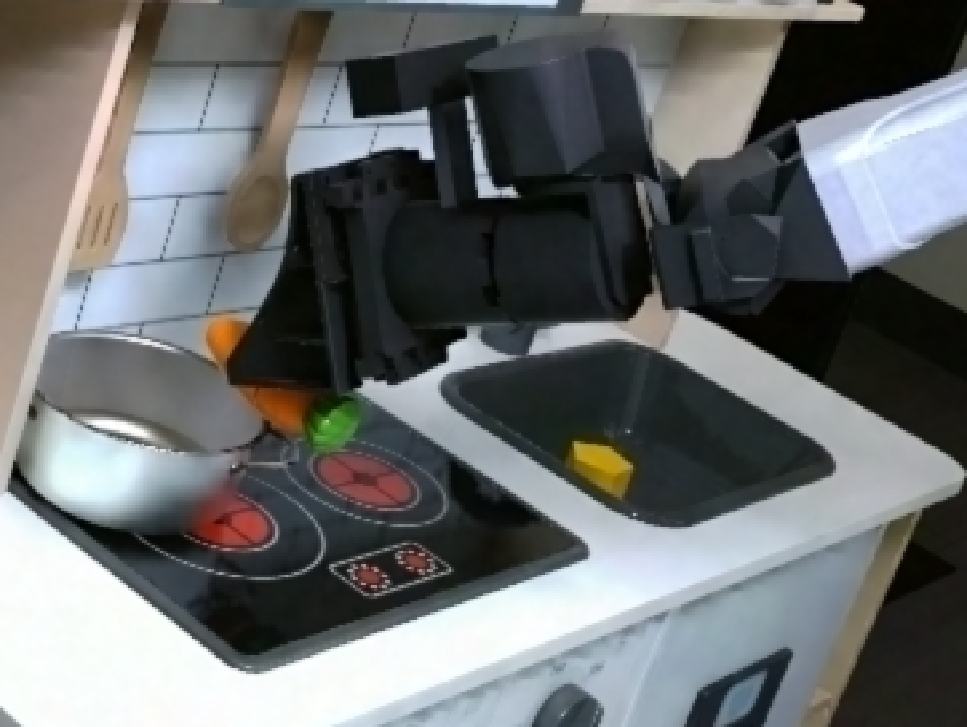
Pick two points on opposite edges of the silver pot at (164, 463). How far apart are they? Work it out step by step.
Physical span ≈ 10.6 cm
Edges: (29, 404), (251, 467)
Apparent span = √((251 - 29)² + (467 - 404)²) = 231 px
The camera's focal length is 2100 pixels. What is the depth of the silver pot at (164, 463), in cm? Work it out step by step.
Depth = focal length × physical span / apparent span = 2100 × 10.6 / 231 = 96.4 cm
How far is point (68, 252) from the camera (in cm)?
93.2
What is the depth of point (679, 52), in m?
1.413
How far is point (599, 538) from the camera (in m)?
1.129
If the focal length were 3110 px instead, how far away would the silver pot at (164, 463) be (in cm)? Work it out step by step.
Depth = focal length × physical span / apparent span = 3110 × 10.6 / 231 = 142.7 cm
